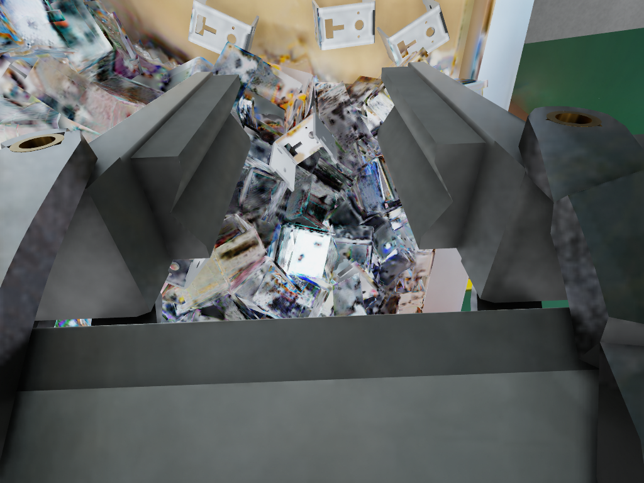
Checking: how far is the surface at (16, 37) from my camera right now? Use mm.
Its depth is about 166 millimetres.

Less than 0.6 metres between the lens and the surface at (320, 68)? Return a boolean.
True

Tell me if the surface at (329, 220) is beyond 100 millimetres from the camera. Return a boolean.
True

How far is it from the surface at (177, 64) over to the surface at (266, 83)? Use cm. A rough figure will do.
I'd say 7 centimetres.

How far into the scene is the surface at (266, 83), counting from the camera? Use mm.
About 216 millimetres.

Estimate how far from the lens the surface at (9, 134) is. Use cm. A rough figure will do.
Roughly 16 centimetres.

